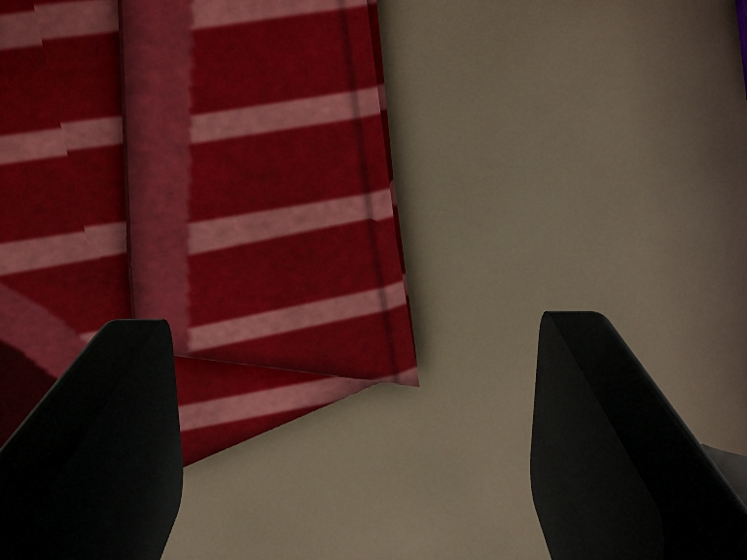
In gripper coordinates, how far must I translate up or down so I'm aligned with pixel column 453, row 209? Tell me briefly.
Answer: It's 0.5 in down.
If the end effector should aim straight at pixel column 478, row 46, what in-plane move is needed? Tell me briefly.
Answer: The move is 1.1 in right and 1.1 in up.
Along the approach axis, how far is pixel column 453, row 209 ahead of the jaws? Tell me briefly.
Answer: It's 5.4 in.
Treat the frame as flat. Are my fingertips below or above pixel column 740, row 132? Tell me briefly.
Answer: In the frame, the fingertips are below pixel column 740, row 132.
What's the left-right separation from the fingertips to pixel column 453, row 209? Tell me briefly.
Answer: 0.9 in right to line up with pixel column 453, row 209.
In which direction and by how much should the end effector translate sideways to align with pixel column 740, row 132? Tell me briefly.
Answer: Should be 4.1 in right.
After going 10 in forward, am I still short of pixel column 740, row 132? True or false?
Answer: false
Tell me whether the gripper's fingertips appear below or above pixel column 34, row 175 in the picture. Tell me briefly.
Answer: The gripper's fingertips appear below pixel column 34, row 175 in the picture.
